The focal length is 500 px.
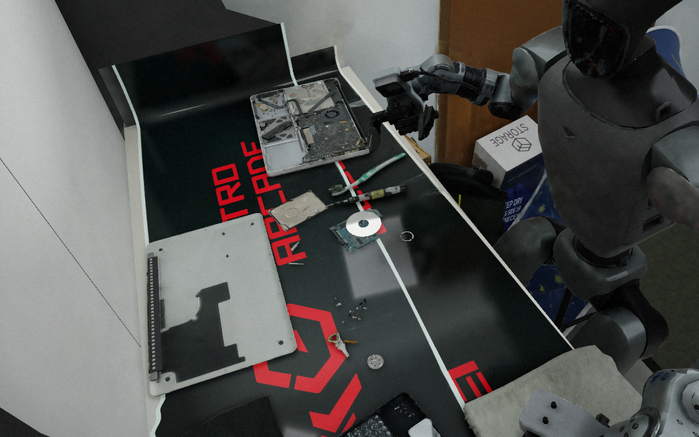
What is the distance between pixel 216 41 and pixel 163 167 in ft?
1.088

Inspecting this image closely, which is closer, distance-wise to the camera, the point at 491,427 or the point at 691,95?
the point at 691,95

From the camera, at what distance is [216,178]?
106.2 cm

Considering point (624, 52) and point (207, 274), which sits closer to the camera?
point (624, 52)

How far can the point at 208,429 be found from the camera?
0.663 meters

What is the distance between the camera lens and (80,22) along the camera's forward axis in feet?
3.509

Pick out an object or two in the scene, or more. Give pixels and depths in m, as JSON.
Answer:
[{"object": "opened laptop chassis", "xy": [341, 125], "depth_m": 1.120}, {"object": "blue drive circuit board", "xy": [360, 242], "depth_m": 0.887}, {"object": "silver laptop bottom cover", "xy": [222, 289], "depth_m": 0.844}, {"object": "silver hard drive case", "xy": [291, 218], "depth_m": 0.950}]

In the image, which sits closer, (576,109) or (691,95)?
(691,95)

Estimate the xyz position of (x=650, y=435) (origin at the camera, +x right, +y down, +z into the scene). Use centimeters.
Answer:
(25.1, 18.1, 41.7)

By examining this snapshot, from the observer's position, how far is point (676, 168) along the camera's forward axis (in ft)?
1.734

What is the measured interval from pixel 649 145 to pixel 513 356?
0.332 metres

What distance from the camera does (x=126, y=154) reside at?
1.157m

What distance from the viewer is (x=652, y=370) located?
998mm

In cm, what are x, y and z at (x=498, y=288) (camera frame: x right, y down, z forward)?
(23.7, 11.1, 79.4)

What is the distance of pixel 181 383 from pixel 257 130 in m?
0.613

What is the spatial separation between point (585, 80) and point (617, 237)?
230 mm

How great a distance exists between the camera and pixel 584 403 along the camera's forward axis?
64.4 cm

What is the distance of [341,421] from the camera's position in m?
0.667
